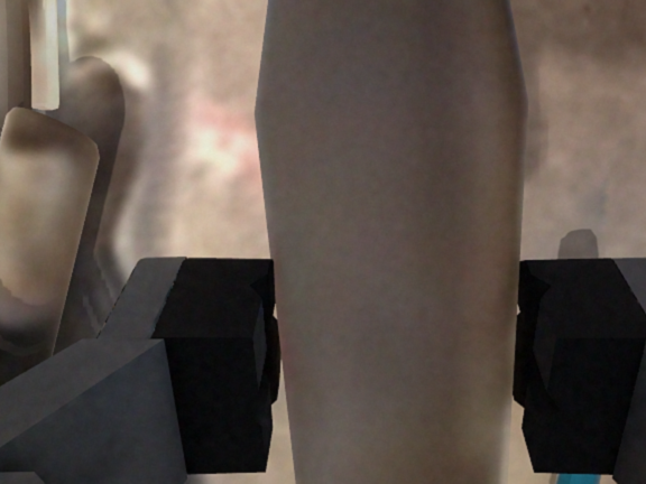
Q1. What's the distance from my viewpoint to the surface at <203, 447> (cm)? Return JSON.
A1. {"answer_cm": 7.3}

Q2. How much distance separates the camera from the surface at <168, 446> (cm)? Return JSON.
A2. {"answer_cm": 7.1}

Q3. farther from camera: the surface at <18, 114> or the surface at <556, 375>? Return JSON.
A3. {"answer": "surface at <18, 114>"}

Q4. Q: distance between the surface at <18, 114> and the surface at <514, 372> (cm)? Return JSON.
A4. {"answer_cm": 14.9}

